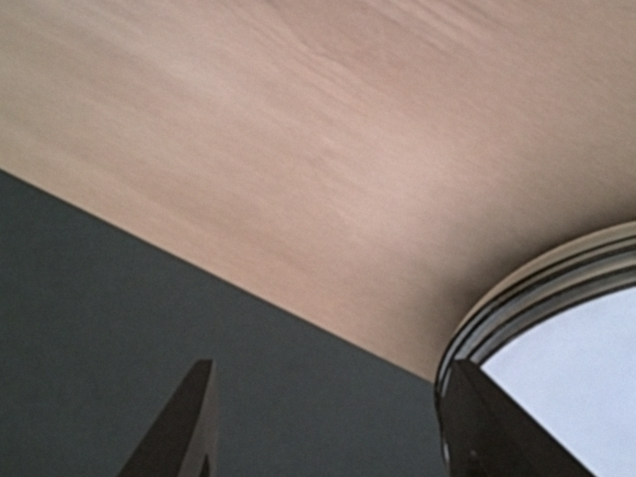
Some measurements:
### Is the spot at [511, 330] still farther away than 5 cm along the line the tool tip is pointing? True or false?
true

### How far is the spot at [511, 330] laterally from where the fingertips are?
right by 6.9 cm

### the spot at [549, 261] less than 20 cm from the end effector fingertips
True or false?
true

